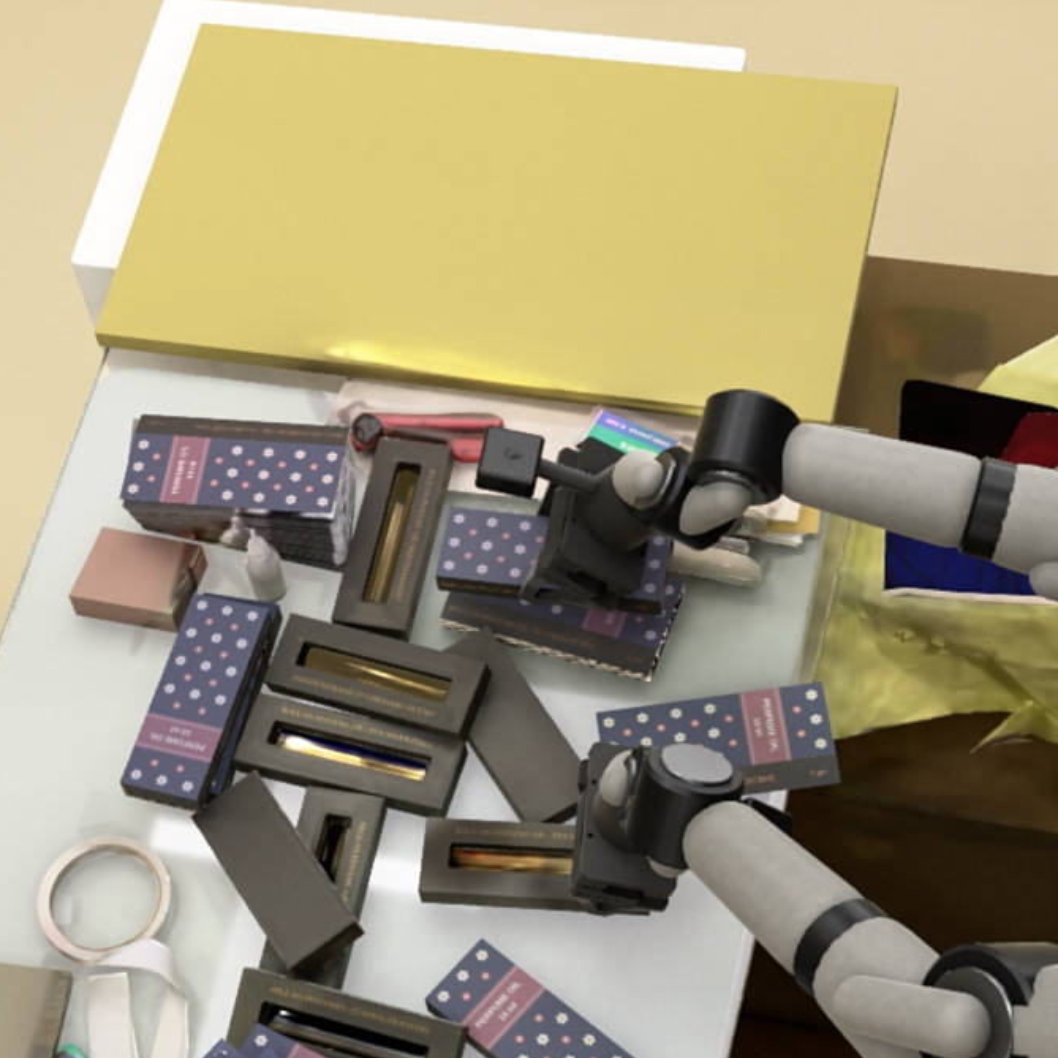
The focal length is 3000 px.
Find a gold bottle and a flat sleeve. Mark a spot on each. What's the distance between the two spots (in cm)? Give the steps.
Gold bottle: pixel (400, 516), depth: about 227.5 cm
Flat sleeve: pixel (304, 483), depth: about 223.5 cm
Gap across the image: about 7.8 cm
Depth gap = 227.5 - 223.5 = 4.0 cm
Distance = sqrt(gap across the image^2 + depth gap^2) = sqrt(7.8^2 + 4.0^2) = 8.8 cm
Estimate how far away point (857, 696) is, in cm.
229.1
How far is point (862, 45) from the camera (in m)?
3.393
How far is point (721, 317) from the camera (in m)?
2.320
